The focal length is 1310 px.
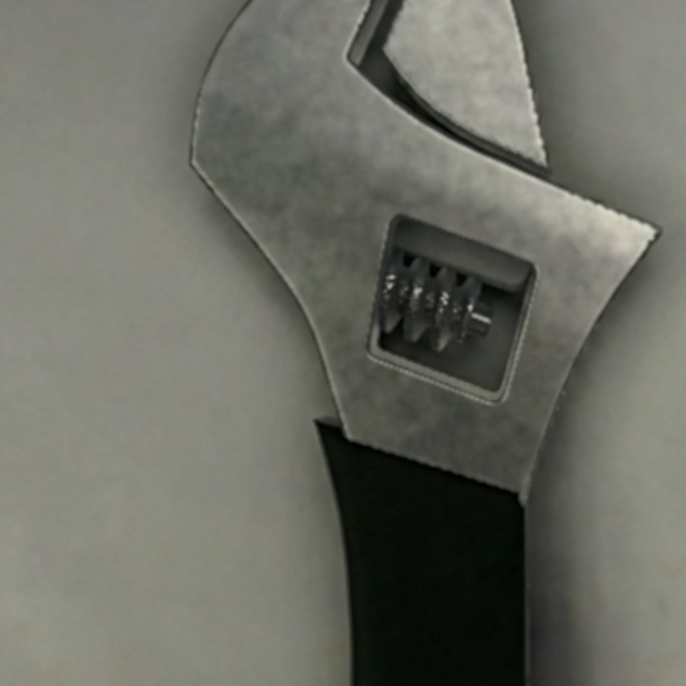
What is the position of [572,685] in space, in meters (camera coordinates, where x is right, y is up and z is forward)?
(0.028, -0.041, 0.154)

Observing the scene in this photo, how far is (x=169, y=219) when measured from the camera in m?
0.156

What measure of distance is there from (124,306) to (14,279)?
1.3cm

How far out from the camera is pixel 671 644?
0.500ft

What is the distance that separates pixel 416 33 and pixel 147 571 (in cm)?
7.0

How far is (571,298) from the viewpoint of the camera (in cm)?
14.0

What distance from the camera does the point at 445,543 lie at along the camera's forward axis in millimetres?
145

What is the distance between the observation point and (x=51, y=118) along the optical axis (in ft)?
0.516

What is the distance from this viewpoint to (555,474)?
0.153 m

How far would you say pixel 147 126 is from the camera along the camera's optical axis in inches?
6.15

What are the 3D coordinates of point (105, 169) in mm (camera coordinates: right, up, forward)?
(-27, 19, 157)

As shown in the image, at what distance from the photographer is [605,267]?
140 mm

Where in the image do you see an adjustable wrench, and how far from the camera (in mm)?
[453,632], 145 mm

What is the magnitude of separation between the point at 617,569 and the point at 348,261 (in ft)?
0.159

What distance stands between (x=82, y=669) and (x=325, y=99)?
0.074 meters
